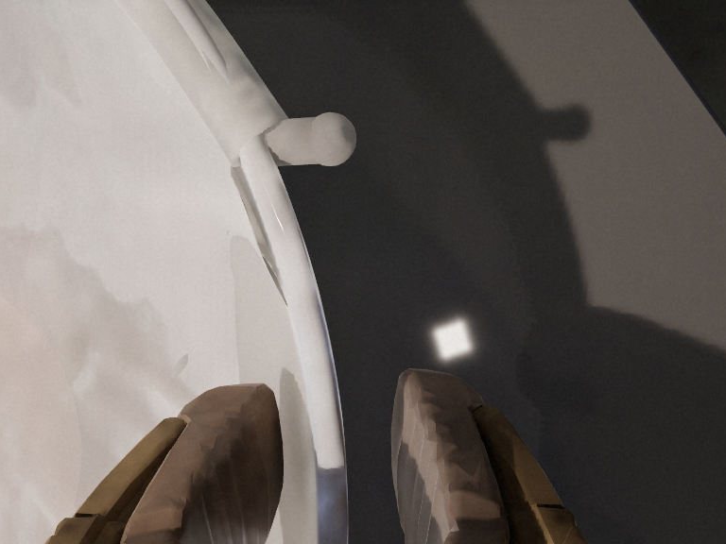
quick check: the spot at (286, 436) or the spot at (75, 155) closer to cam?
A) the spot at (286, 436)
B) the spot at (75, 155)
A
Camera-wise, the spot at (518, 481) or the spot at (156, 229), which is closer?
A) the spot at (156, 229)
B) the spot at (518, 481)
B
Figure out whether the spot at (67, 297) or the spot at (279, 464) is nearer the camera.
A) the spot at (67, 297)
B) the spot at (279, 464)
B
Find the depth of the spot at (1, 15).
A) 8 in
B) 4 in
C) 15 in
A
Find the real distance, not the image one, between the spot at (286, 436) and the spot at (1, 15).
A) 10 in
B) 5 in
B
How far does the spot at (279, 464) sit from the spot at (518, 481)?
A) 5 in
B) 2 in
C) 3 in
B
